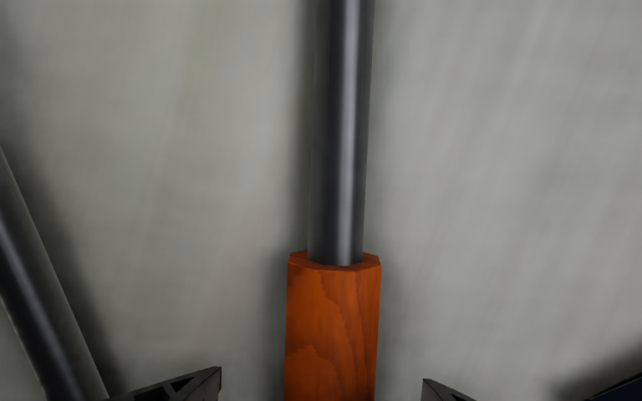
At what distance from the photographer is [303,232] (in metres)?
0.125

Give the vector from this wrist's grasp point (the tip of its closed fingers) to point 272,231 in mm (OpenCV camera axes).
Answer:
(-10, -28, 9)

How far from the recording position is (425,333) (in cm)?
12.8

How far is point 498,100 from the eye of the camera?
118 mm

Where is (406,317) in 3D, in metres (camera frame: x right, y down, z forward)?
(0.018, 0.024, 0.128)

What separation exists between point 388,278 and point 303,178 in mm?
27

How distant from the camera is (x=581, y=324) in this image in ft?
0.416

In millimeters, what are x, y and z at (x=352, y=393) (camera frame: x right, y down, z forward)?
(6, 35, 112)

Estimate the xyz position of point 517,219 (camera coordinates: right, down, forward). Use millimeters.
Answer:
(39, 4, 123)

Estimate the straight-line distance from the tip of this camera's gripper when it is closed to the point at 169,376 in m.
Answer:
0.036

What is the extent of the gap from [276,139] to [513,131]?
46 millimetres

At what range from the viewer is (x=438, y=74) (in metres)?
0.118

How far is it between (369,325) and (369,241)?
0.74 inches

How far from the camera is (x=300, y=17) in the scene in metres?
0.116

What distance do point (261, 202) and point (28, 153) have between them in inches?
1.84

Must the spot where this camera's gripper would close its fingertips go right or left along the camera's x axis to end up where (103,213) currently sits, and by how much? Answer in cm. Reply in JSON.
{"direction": "left", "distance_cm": 4.4}

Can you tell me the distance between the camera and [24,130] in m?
0.122

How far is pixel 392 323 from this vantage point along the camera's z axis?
0.128m

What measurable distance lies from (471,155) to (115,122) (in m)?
0.069

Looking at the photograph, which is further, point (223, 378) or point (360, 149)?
point (223, 378)

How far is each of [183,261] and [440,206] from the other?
2.07 inches

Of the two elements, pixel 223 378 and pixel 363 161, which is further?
pixel 223 378

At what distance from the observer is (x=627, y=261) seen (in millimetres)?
124
